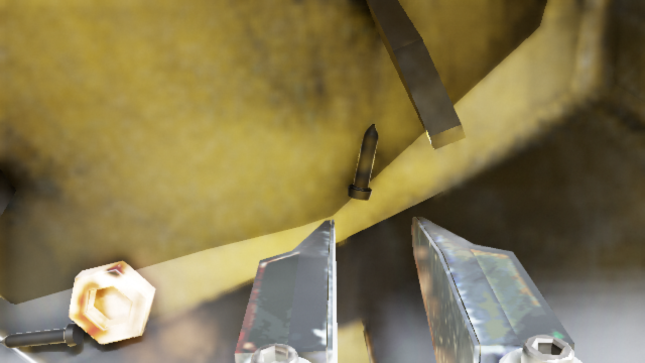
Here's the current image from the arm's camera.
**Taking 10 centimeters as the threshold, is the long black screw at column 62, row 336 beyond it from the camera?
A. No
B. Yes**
B

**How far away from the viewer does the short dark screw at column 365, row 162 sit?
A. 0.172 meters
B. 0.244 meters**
A

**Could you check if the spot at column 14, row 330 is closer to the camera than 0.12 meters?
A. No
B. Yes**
A

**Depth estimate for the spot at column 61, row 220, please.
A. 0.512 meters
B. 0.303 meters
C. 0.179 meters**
C

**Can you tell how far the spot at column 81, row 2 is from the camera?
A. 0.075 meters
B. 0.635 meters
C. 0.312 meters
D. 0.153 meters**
D

